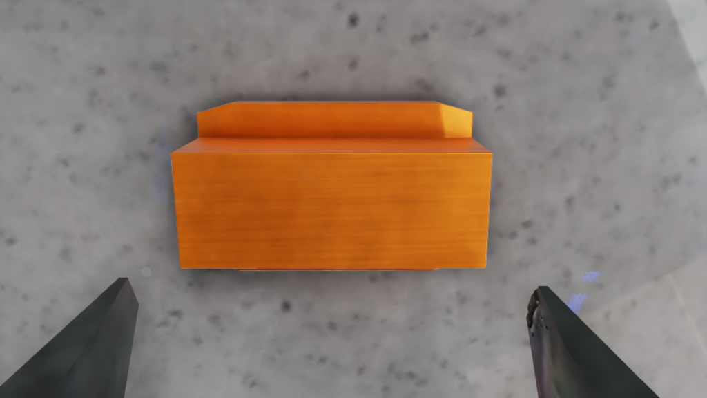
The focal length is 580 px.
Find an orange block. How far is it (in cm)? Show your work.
Location: (371, 209)
Opposite edges: (173, 185), (490, 185)
Apparent span = 490 - 173 = 317 px
Physical span: about 6.0 cm
Depth = focal length * physical span / apparent span = 580 * 6.0 / 317 = 11.0 cm
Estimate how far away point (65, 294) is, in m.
0.141
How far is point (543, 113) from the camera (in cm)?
13.0
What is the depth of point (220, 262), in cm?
11.3
